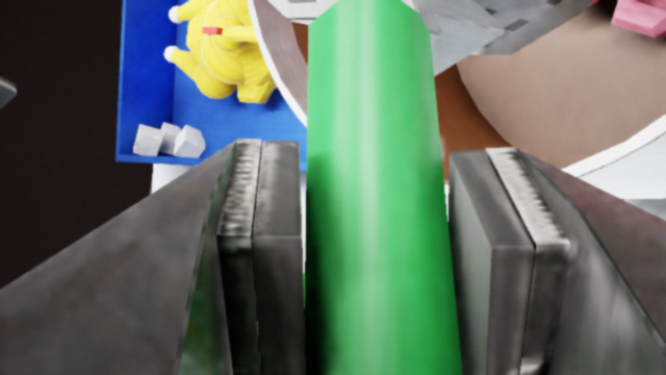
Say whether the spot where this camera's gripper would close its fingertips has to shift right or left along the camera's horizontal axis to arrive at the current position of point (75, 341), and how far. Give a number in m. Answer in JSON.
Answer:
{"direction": "left", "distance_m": 0.018}

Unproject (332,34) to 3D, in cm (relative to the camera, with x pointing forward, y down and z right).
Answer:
(8.0, -1.7, 0.0)

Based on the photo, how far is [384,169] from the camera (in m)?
0.070

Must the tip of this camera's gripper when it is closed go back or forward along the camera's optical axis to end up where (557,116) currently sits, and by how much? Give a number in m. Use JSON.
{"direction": "forward", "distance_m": 0.177}

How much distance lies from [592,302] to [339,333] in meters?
0.022

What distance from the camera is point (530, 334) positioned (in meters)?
0.060

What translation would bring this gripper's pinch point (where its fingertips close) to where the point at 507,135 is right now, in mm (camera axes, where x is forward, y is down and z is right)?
(190, -27, 59)

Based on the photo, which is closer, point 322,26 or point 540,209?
point 540,209

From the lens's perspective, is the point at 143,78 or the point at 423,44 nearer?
the point at 423,44

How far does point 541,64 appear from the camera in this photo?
259 mm

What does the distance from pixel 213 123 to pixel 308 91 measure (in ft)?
1.087

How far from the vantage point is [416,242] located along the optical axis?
0.067 m

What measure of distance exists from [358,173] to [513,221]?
0.016 metres

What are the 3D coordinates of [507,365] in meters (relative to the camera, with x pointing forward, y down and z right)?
(0.061, 0.015, 0.015)

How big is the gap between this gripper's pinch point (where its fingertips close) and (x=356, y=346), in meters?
0.018

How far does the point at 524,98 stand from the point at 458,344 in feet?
0.696

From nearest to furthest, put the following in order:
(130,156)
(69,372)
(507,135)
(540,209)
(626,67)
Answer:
(69,372) < (540,209) < (626,67) < (507,135) < (130,156)

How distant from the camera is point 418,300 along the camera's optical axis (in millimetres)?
64

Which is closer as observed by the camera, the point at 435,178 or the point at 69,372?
the point at 69,372

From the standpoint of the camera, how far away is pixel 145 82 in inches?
16.46

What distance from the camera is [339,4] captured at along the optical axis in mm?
81

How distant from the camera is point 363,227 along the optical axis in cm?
6.7

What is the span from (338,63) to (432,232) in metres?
0.021

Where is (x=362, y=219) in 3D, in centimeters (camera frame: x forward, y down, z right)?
(6.7, 0.3, 0.3)

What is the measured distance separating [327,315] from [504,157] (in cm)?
2.4

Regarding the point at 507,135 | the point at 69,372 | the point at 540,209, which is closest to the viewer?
the point at 69,372

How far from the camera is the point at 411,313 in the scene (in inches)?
2.46
